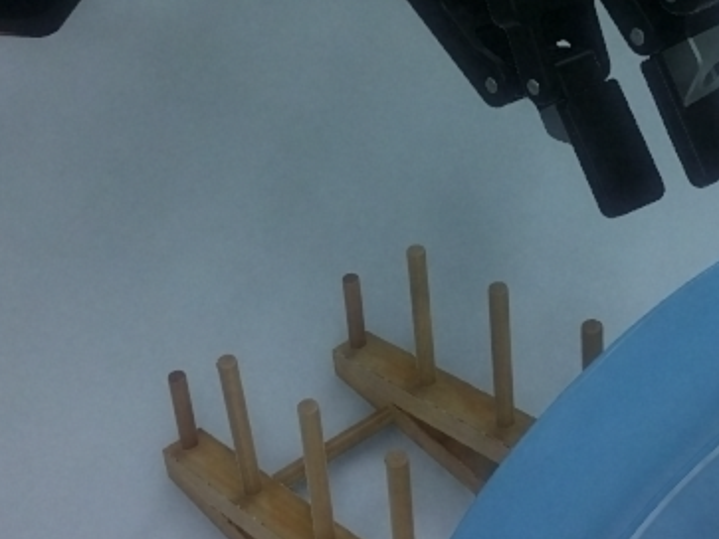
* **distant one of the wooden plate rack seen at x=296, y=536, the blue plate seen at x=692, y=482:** The wooden plate rack
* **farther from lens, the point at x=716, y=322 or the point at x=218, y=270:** The point at x=218, y=270
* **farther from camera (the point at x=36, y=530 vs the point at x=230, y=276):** The point at x=230, y=276
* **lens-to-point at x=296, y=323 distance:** 0.860 m
